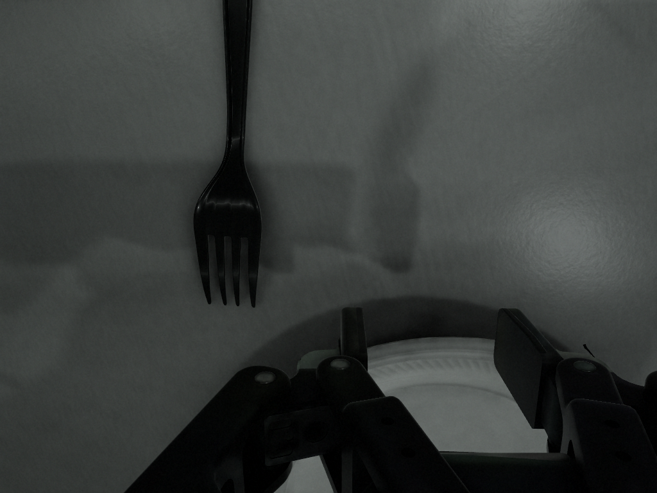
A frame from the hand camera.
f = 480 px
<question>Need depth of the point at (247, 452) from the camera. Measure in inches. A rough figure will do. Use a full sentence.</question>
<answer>In camera coordinates, the point at (247, 452) has a depth of 5 in.</answer>
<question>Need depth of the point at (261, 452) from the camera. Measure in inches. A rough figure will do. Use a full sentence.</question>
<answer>In camera coordinates, the point at (261, 452) has a depth of 5 in.</answer>
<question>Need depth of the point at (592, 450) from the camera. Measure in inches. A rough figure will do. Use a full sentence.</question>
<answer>In camera coordinates, the point at (592, 450) has a depth of 3 in.</answer>
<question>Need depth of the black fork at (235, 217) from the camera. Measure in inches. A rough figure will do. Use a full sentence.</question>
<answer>In camera coordinates, the black fork at (235, 217) has a depth of 8 in.</answer>
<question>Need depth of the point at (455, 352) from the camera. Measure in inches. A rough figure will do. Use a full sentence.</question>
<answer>In camera coordinates, the point at (455, 352) has a depth of 8 in.</answer>
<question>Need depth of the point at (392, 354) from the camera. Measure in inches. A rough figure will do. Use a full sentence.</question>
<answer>In camera coordinates, the point at (392, 354) has a depth of 8 in.</answer>
